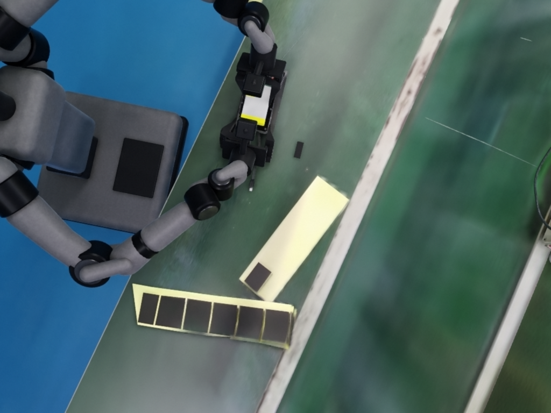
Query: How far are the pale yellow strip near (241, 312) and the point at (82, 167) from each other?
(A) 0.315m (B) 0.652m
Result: B
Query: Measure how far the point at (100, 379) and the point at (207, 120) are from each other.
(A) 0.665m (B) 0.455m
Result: A
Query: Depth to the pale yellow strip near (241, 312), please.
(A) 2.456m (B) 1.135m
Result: B
